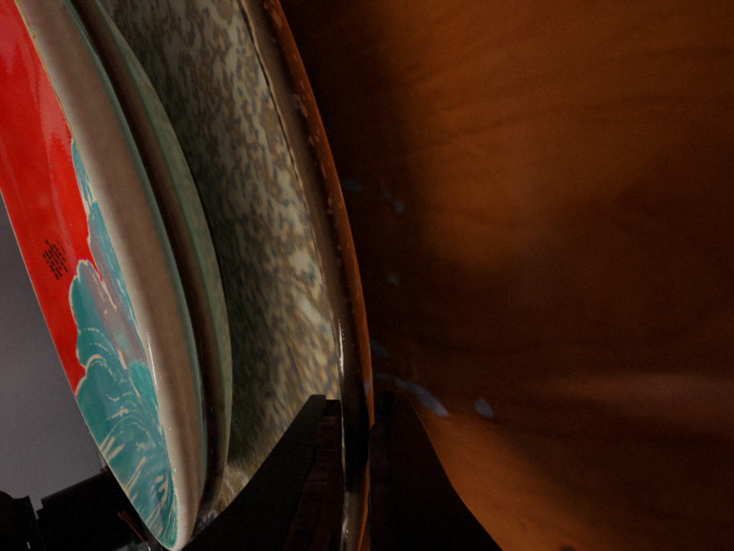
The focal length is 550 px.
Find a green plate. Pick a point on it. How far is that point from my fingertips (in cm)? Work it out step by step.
Where the fingertips would meet: pixel (356, 427), depth ≈ 10.0 cm
Green plate: pixel (213, 327), depth ≈ 12.7 cm
Forward = object depth - fingertip depth = 12.7 - 10.0 = 2.7 cm
Right of the fingertips ≈ -3.3 cm
Down from the fingertips ≈ -1.6 cm
Distance = sqrt(forward^2 + right^2 + down^2) = sqrt(2.7^2 + (-3.3)^2 + (-1.6)^2) = 4.6 cm
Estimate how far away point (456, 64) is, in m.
0.083
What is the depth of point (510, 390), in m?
0.093
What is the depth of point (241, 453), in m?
0.199
